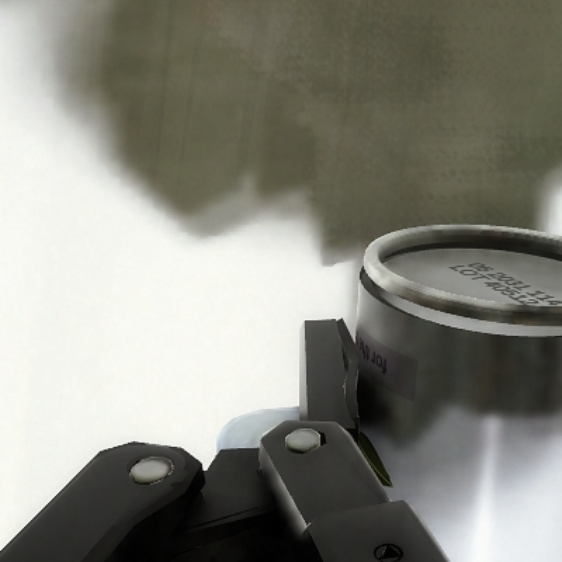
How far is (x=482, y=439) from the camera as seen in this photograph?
13.6 cm

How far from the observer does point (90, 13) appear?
163mm

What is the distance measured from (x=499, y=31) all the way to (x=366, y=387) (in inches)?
3.45

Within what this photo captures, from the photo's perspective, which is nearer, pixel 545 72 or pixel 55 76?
pixel 55 76

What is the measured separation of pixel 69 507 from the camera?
0.362 ft

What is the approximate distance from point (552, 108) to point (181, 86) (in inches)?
3.24

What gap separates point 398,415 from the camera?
0.466 ft

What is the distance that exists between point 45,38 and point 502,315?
0.085 m

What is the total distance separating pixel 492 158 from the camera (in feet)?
0.690

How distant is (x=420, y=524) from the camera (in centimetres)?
9.9

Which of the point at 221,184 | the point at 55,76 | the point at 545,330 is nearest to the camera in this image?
the point at 545,330

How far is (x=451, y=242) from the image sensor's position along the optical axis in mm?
169

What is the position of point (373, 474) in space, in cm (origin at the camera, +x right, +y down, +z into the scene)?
(1.0, 2.2, 11.6)

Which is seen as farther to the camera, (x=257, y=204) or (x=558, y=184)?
(x=558, y=184)

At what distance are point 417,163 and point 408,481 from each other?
8.0cm

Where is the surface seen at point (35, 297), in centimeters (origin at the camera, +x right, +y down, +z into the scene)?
(-4.3, 0.3, 17.9)

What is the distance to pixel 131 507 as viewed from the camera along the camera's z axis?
111 millimetres

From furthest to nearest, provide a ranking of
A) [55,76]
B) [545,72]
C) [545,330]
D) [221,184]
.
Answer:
[545,72]
[221,184]
[55,76]
[545,330]

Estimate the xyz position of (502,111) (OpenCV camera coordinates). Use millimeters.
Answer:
(45, -34, 207)

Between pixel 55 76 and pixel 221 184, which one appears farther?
pixel 221 184

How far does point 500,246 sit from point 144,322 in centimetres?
6.7

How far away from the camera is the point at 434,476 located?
141 millimetres

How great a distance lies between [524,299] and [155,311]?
74 millimetres
